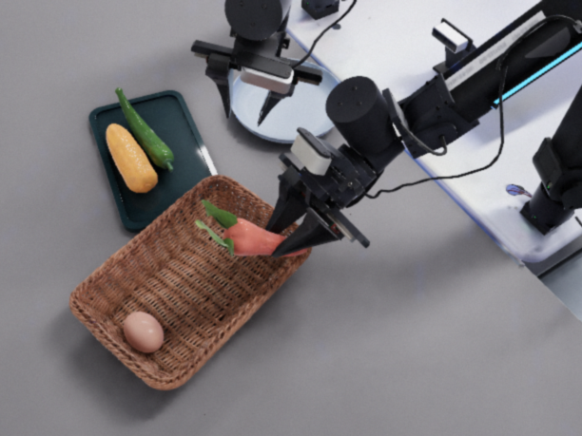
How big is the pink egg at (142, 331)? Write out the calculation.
Actual size ~ 5.7 cm
Opposite edges: (127, 316), (158, 347)
Size in pixels = sqrt((158 - 127)**2 + (347 - 316)**2) = 44 px
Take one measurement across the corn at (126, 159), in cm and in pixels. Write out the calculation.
Actual size ~ 4.7 cm
Opposite edges: (116, 166), (142, 150)
Size in pixels = sqrt((142 - 116)**2 + (166 - 150)**2) = 31 px
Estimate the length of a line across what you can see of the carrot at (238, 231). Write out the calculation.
Actual size ~ 4.1 cm
Opposite edges: (229, 251), (244, 219)
Size in pixels = sqrt((244 - 229)**2 + (251 - 219)**2) = 35 px
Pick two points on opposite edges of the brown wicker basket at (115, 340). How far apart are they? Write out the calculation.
Actual size ~ 28.8 cm
Opposite edges: (112, 353), (264, 201)
Size in pixels = sqrt((264 - 112)**2 + (353 - 201)**2) = 215 px
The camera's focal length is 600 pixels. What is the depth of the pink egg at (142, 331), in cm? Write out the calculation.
Distance = focal length * actual size / size in pixels = 600 * 5.7 / 44 = 77.7 cm
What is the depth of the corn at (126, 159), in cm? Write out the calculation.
Distance = focal length * actual size / size in pixels = 600 * 4.7 / 31 = 91.0 cm
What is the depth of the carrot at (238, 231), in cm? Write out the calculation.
Distance = focal length * actual size / size in pixels = 600 * 4.1 / 35 = 70.3 cm
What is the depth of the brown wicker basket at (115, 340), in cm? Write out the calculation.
Distance = focal length * actual size / size in pixels = 600 * 28.8 / 215 = 80.4 cm
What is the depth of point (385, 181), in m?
0.968
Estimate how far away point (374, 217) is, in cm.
92.8
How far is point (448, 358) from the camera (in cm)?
80.2
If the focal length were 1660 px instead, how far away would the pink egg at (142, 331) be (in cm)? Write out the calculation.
Distance = focal length * actual size / size in pixels = 1660 * 5.7 / 44 = 215.0 cm
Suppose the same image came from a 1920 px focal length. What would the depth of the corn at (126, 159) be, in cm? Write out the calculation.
Distance = focal length * actual size / size in pixels = 1920 * 4.7 / 31 = 291.1 cm
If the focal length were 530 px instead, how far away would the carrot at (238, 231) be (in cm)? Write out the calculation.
Distance = focal length * actual size / size in pixels = 530 * 4.1 / 35 = 62.1 cm
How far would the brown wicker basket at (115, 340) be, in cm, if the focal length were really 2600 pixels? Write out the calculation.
Distance = focal length * actual size / size in pixels = 2600 * 28.8 / 215 = 348.3 cm
